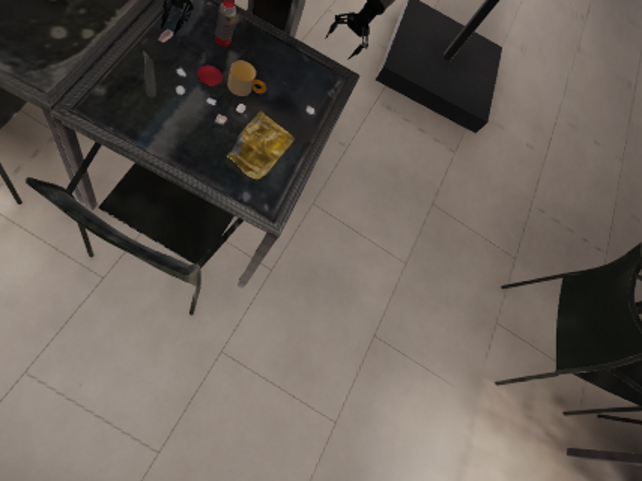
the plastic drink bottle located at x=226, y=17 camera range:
4.8 feet
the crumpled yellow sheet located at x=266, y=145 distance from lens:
4.8 feet
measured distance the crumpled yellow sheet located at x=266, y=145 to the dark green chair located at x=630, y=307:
4.8 feet
